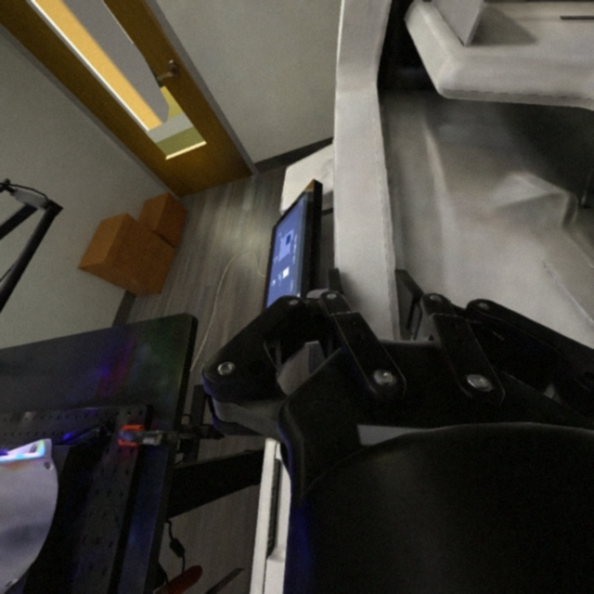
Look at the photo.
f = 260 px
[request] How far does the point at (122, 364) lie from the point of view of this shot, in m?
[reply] About 0.472 metres
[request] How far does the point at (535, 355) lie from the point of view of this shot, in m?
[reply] About 0.094 metres
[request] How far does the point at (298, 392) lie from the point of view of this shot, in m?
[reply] About 0.076 metres
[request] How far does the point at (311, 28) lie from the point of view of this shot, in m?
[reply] About 1.465 metres
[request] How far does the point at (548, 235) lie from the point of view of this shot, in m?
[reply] About 0.197 metres
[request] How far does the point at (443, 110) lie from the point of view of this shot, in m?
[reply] About 0.274 metres
